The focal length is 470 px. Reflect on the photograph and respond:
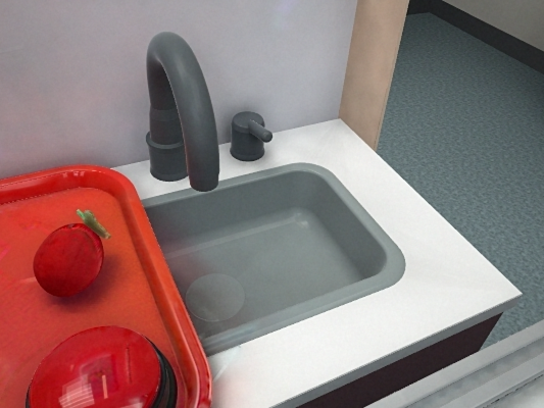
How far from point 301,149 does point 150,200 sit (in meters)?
0.179

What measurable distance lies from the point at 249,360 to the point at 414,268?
16.5 cm

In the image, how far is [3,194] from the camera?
0.425m

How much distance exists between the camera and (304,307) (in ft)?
1.183

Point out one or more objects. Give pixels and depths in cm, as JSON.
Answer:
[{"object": "tap handle", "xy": [242, 123], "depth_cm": 48.0}, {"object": "red plush fruit", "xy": [61, 265], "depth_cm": 32.5}]

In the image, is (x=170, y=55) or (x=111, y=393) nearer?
(x=111, y=393)

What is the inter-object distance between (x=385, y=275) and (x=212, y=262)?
6.93 inches

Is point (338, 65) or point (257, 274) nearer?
point (257, 274)

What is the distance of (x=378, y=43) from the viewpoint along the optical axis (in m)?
0.477

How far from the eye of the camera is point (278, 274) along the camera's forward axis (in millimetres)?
465

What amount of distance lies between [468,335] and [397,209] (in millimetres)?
131

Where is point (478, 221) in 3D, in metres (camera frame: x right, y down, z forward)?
(0.694, 0.060, 1.556)

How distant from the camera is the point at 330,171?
494 mm

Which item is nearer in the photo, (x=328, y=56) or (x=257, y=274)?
(x=257, y=274)

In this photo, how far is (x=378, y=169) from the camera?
505 mm

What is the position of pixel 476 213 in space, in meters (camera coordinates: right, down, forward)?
(0.700, 0.033, 1.587)

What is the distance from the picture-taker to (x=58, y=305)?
34.9cm

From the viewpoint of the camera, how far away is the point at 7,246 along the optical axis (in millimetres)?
389
